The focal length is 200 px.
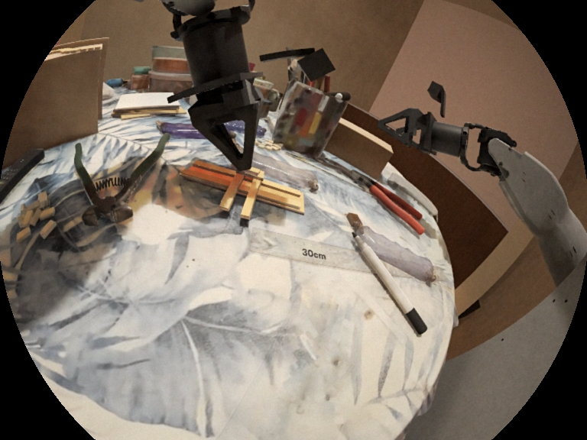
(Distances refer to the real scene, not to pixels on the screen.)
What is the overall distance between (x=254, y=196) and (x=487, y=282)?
3.960 ft

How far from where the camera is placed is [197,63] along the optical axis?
0.406ft

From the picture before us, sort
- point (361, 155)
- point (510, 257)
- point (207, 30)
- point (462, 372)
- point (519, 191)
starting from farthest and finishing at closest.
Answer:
1. point (510, 257)
2. point (361, 155)
3. point (519, 191)
4. point (462, 372)
5. point (207, 30)

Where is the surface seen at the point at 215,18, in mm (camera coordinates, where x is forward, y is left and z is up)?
(98, 62, 162)

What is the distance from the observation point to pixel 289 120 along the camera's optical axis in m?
0.33

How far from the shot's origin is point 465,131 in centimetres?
22.7

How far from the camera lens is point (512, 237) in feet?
1.97

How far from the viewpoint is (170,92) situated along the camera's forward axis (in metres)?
0.41

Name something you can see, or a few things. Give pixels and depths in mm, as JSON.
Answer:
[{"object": "red-handled pliers", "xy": [384, 196], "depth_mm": 347}, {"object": "green-handled nipper pliers", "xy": [116, 208], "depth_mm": 128}, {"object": "clear ruler", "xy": [309, 250], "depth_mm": 202}, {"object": "plain brown box", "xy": [361, 154], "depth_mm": 437}, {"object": "large mosaic container", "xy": [299, 126], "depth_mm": 332}, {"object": "translucent glass cutter", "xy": [381, 243], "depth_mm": 229}]

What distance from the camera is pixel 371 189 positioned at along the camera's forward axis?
0.36m

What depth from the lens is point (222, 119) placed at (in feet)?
0.55

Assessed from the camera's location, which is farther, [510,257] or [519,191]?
[510,257]

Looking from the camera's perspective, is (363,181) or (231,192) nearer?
(231,192)

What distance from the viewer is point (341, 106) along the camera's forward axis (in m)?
0.32

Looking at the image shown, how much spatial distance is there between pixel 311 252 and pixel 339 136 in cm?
33.8

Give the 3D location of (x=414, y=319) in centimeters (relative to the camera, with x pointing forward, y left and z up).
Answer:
(16.8, -12.6, -10.3)

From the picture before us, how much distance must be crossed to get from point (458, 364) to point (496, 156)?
0.967ft

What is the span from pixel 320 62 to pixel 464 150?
279 millimetres
